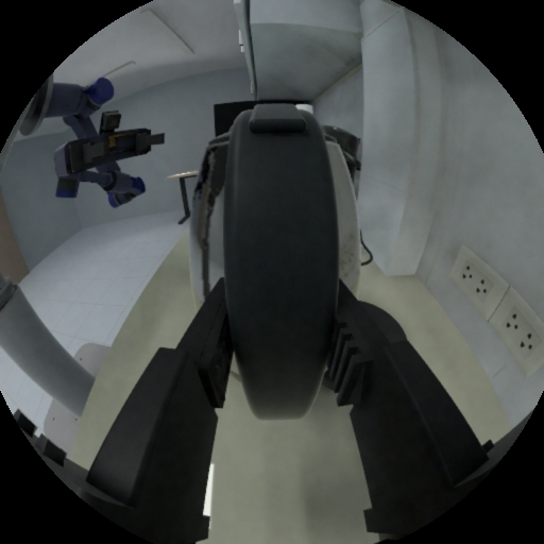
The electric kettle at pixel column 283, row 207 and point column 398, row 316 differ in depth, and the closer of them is the electric kettle at pixel column 283, row 207.
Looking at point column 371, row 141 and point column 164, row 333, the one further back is point column 371, row 141.
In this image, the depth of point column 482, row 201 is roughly 181 mm.
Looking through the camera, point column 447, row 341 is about 234 mm away.
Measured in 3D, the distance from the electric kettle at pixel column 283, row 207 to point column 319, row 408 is 226 mm.
